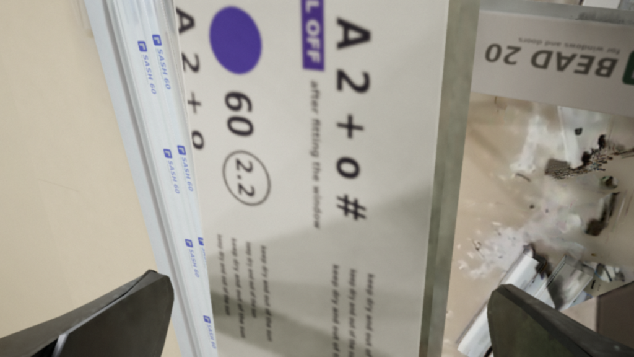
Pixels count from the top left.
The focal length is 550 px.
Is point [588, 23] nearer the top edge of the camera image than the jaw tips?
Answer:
Yes
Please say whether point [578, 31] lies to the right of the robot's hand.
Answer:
Yes
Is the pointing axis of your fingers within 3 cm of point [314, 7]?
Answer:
No
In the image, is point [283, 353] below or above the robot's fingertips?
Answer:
Below
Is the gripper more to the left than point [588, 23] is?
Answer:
Yes
